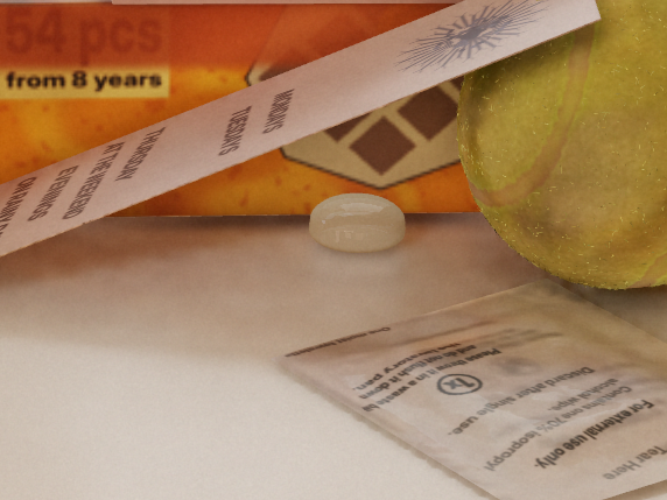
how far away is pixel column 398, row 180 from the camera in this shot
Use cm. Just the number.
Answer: 57.1
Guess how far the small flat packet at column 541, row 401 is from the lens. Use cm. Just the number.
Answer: 47.8
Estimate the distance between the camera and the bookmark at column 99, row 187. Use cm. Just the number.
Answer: 52.6
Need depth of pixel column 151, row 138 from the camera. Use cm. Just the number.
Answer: 54.2
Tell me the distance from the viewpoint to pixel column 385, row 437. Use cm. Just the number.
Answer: 47.2
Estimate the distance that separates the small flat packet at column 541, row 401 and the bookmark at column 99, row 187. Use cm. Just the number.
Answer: 10.1
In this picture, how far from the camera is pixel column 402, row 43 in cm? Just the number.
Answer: 53.1
